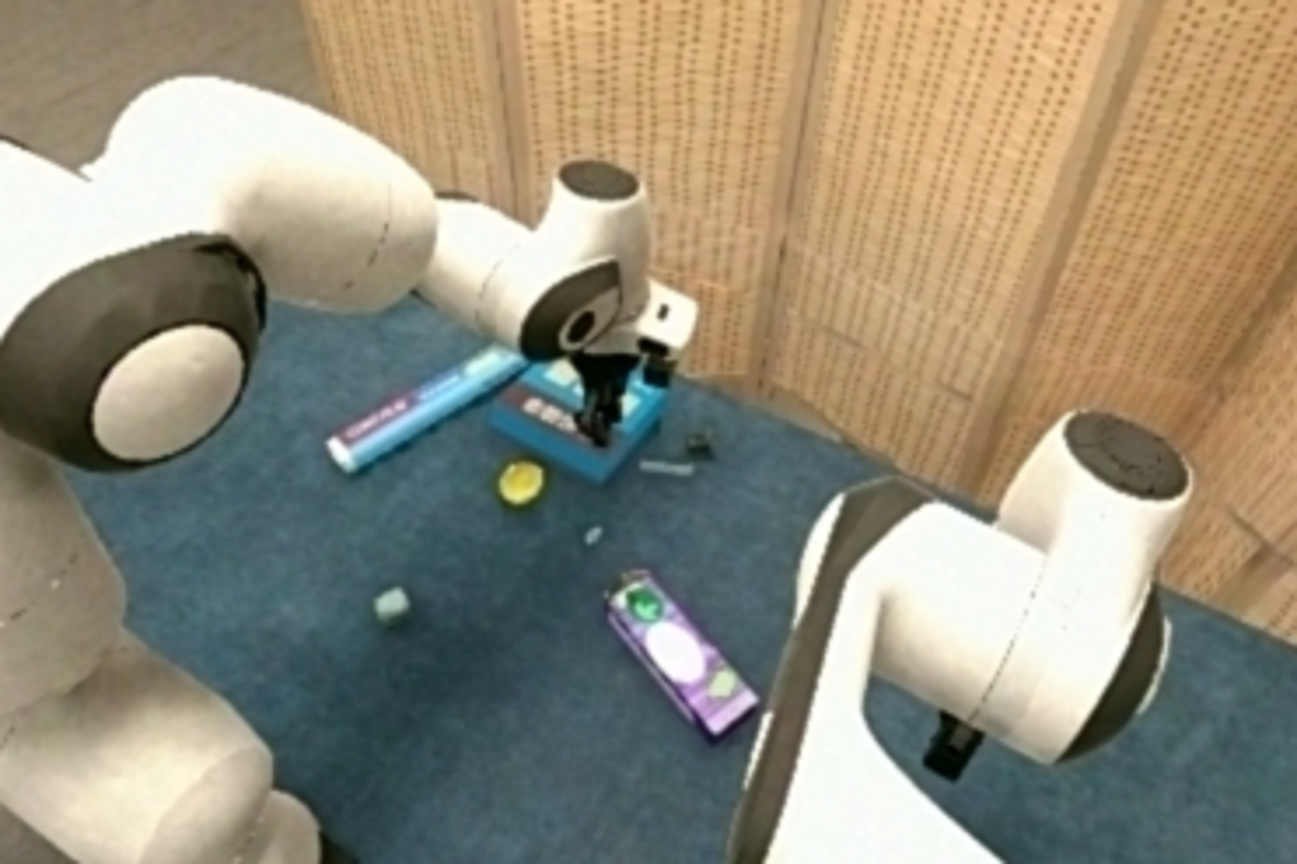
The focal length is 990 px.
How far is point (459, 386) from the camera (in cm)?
121.9
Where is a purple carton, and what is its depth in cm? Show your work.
Location: (714, 680)
Opposite edges: (622, 586), (737, 727)
Size in the image = sqrt((737 - 622)^2 + (727 - 586)^2) = 182 px
Physical size: about 19.3 cm
Depth = focal length * physical size / size in the image = 990 * 19.3 / 182 = 105.0 cm
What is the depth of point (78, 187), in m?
0.454
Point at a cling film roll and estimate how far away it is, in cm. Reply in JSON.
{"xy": [393, 418], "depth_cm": 117.1}
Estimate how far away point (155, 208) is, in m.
0.464
